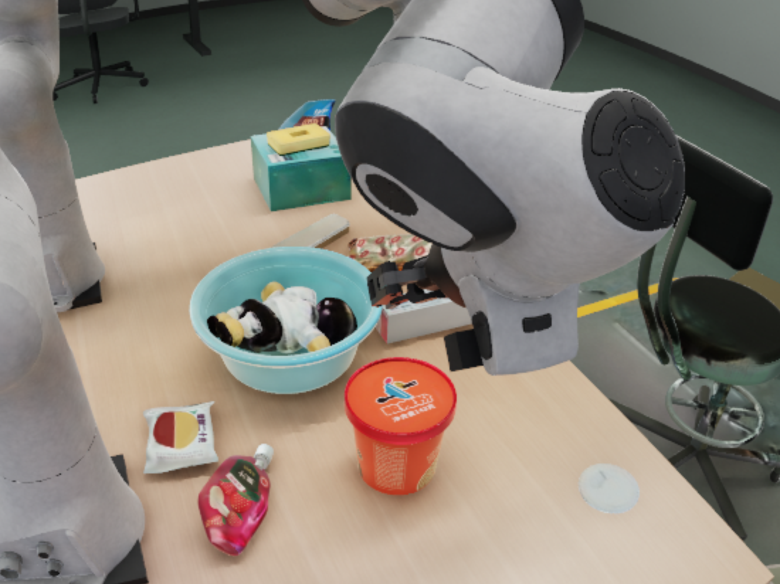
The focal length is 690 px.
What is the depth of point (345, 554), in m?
0.654
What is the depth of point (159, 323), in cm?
95.1
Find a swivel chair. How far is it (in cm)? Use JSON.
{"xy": [725, 210], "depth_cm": 90.9}
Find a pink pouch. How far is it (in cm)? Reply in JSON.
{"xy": [224, 495], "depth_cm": 66.1}
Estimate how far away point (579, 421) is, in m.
0.802
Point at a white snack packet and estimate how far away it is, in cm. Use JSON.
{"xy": [182, 447], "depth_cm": 74.0}
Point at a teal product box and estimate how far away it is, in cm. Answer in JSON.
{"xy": [325, 172], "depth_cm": 120.3}
